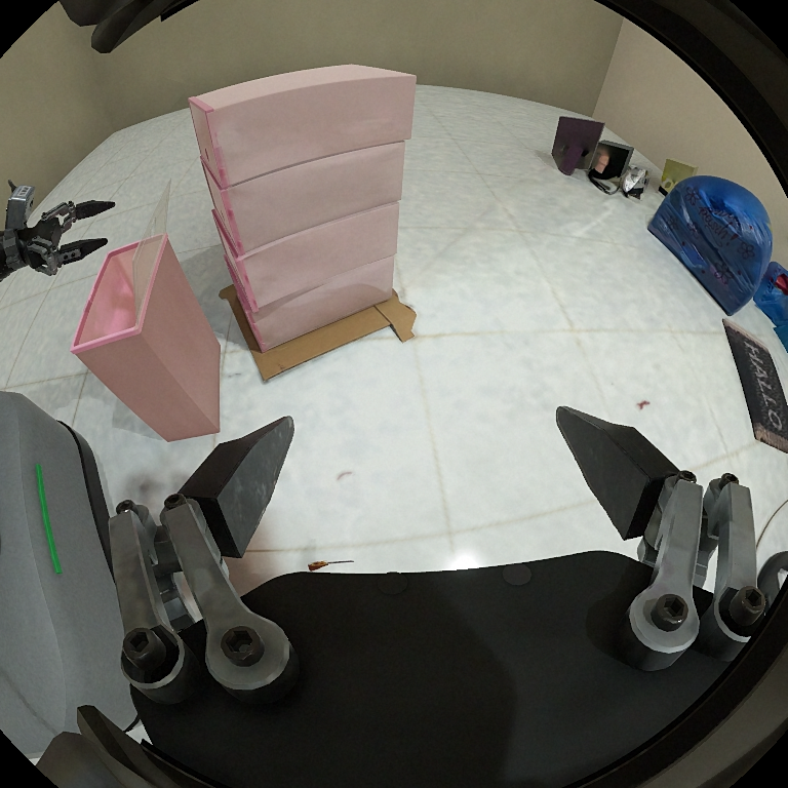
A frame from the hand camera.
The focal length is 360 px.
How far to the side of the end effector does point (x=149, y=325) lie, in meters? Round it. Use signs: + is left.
+0.33

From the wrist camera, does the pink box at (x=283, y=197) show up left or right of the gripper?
left

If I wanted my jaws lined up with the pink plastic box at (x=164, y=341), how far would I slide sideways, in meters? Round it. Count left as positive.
+0.33

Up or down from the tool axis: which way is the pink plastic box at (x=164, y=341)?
down

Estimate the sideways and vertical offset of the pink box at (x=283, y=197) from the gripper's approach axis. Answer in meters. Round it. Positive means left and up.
+0.18, +0.15

